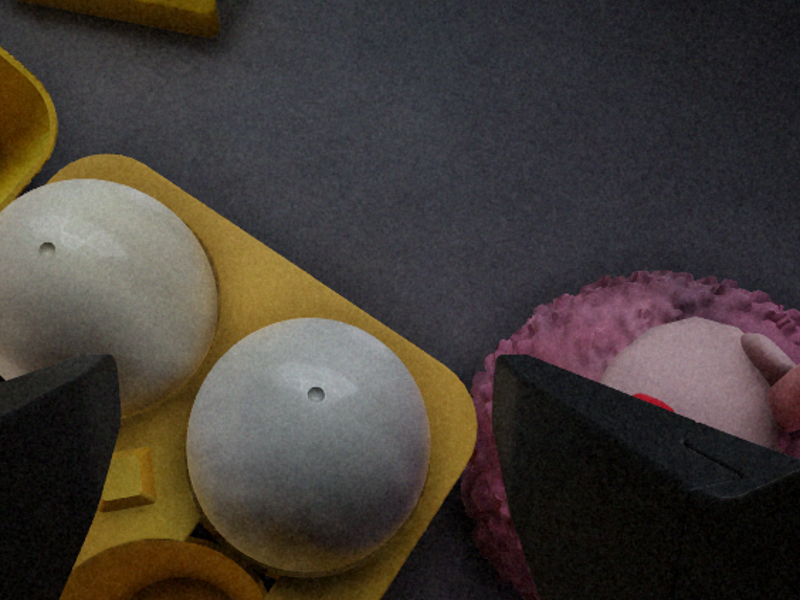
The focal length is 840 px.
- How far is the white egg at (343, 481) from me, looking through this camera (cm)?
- Approximately 11.7 centimeters.
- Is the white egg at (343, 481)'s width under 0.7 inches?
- No.
